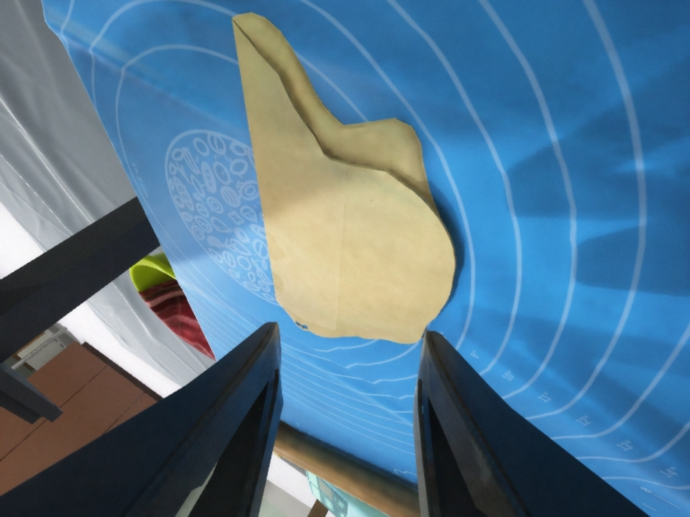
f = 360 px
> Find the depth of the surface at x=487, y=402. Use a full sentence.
From the lens, the surface at x=487, y=402 is about 6.3 cm away.
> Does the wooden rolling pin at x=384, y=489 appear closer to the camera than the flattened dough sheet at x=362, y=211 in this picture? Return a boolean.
False
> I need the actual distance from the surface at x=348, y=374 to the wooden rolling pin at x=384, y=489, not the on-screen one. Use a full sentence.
Going straight from the surface at x=348, y=374 to the wooden rolling pin at x=384, y=489 covers 13.3 cm.
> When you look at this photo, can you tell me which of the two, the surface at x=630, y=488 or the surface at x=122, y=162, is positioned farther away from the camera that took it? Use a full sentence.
Out of the surface at x=630, y=488 and the surface at x=122, y=162, the one further from the camera is the surface at x=122, y=162.
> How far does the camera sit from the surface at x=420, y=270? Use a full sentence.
The surface at x=420, y=270 is at a depth of 11.7 cm.
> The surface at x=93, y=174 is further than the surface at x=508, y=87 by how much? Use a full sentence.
How much farther the surface at x=93, y=174 is than the surface at x=508, y=87 from the camera: 65.6 cm.
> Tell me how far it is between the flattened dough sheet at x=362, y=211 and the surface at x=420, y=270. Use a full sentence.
The real-world distance between the flattened dough sheet at x=362, y=211 and the surface at x=420, y=270 is approximately 2.7 cm.
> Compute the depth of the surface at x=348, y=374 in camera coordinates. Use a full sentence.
The distance from the camera to the surface at x=348, y=374 is 20.9 cm.
